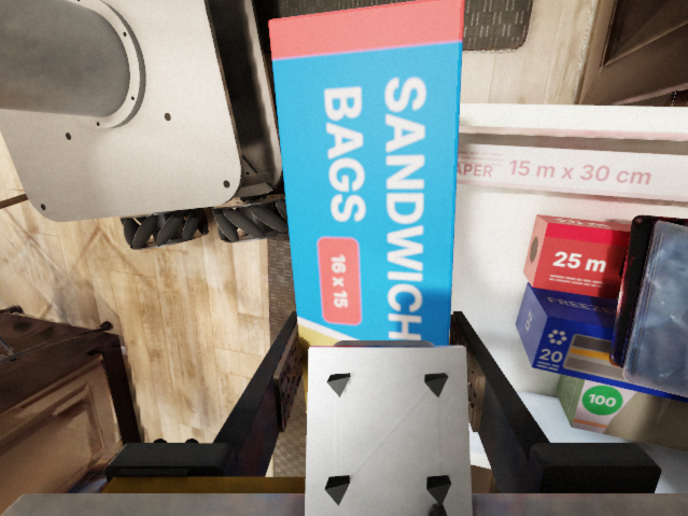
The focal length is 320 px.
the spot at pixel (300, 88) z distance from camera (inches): 4
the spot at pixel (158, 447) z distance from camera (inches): 3
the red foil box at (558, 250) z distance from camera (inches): 11
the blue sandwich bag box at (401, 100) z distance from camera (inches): 4
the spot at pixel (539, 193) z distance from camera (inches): 12
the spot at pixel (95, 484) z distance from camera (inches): 44
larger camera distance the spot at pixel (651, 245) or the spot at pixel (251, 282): spot at pixel (251, 282)
